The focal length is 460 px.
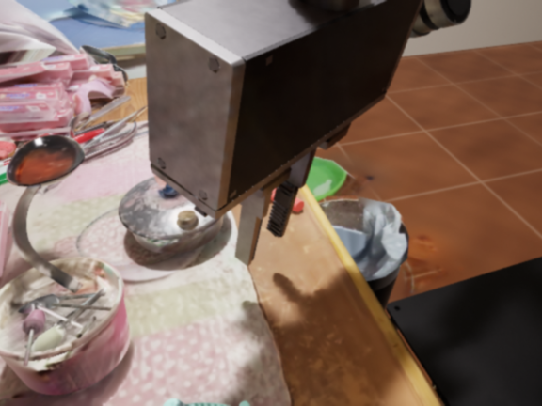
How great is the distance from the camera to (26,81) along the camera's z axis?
22.44 inches

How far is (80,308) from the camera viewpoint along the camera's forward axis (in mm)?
293

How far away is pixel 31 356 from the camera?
0.847 feet

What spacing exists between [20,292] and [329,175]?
1.410 meters

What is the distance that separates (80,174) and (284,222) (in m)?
0.259

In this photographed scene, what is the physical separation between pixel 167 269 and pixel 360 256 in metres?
0.901

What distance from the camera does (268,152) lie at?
0.206m

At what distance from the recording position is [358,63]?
229 millimetres

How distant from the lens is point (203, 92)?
16.4 centimetres

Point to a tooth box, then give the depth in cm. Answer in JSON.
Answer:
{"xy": [1, 96], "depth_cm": 54.4}

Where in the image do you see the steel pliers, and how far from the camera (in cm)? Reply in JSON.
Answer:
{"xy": [118, 144], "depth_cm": 51.7}

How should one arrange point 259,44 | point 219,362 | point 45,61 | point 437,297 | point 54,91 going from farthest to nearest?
point 437,297, point 45,61, point 54,91, point 219,362, point 259,44

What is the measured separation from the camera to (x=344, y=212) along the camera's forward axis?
123.0 centimetres

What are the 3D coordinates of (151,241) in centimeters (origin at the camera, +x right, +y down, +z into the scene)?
(-9.4, 3.0, 37.1)

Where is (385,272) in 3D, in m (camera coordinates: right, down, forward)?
(0.262, 0.158, 1.029)

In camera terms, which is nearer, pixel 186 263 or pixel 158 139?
pixel 158 139

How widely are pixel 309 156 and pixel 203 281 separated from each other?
13.9 cm

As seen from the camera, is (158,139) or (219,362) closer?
(158,139)

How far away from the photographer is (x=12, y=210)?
1.444ft
